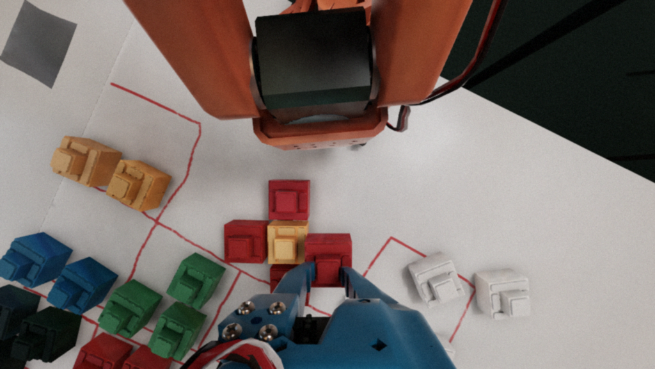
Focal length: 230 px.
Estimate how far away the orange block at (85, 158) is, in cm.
19.9
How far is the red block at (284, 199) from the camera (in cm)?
18.6
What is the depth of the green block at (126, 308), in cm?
19.9
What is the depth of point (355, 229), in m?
0.21
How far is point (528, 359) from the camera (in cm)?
21.3
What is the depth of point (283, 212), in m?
0.18
